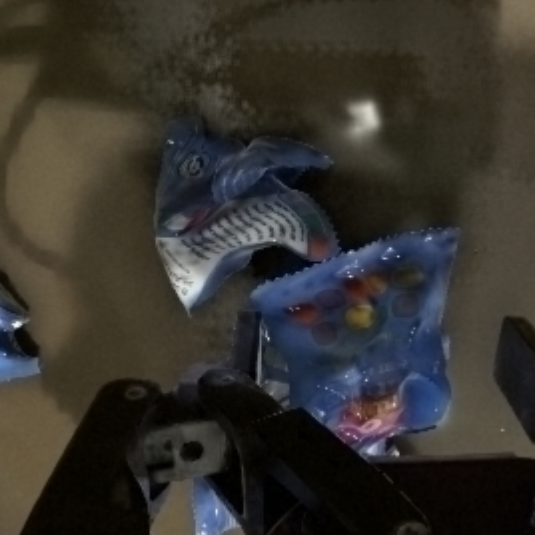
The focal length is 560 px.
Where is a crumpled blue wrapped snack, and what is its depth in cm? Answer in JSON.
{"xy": [252, 208], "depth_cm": 16.6}
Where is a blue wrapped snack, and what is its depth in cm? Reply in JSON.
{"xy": [368, 382], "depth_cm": 16.4}
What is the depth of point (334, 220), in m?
0.189
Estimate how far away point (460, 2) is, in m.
0.160
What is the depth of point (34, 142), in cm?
17.6
